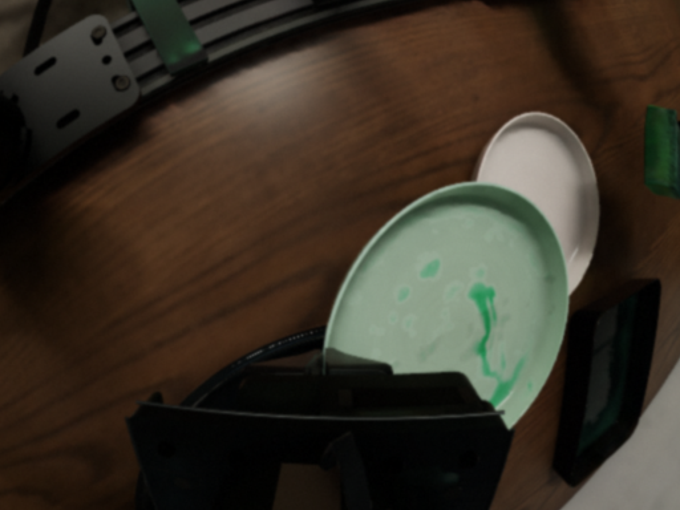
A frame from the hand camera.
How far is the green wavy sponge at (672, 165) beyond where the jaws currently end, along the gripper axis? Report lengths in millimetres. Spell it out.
Forty-five millimetres.
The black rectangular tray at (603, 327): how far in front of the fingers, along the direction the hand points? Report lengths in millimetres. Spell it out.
One hundred ninety-eight millimetres.
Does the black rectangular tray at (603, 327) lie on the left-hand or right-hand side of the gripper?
Right.
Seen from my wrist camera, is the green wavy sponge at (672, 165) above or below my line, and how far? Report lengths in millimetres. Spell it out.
Up one hundred twenty millimetres.
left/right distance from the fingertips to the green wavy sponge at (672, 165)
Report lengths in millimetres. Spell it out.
Right two hundred sixty-one millimetres.
